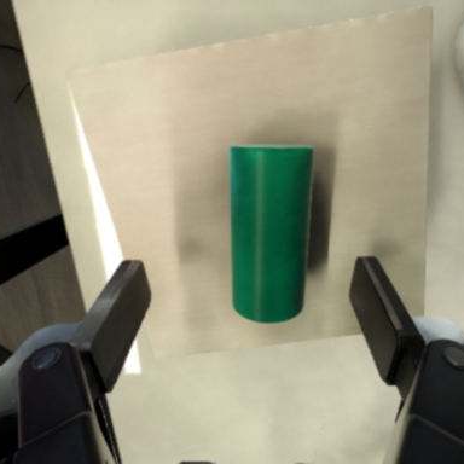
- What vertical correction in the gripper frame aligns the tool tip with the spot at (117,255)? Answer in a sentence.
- The up/down move of the end effector in its own frame that lines it up with the spot at (117,255) is 4.4 cm down.
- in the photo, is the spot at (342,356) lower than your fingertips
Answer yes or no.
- Yes.
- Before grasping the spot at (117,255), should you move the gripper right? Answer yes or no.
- No
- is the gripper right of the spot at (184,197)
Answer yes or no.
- Yes
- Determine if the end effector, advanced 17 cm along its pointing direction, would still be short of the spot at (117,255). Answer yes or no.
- No
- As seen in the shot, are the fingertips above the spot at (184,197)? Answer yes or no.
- No.
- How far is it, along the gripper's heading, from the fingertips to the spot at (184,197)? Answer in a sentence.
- The forward distance from the fingertips along the gripper's pointing direction to the spot at (184,197) is 1.6 cm.
